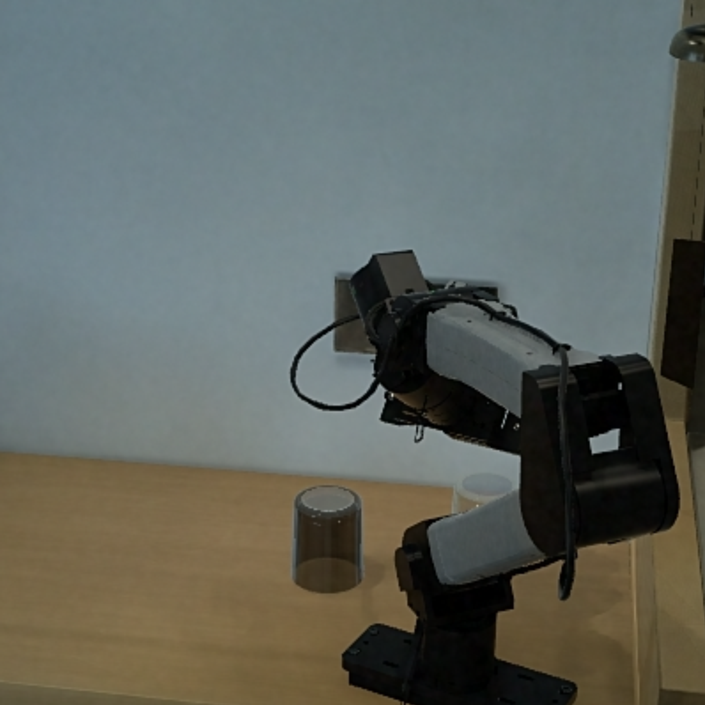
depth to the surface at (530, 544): 3.6 feet
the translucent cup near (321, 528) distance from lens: 4.8 feet
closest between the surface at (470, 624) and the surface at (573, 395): the surface at (573, 395)
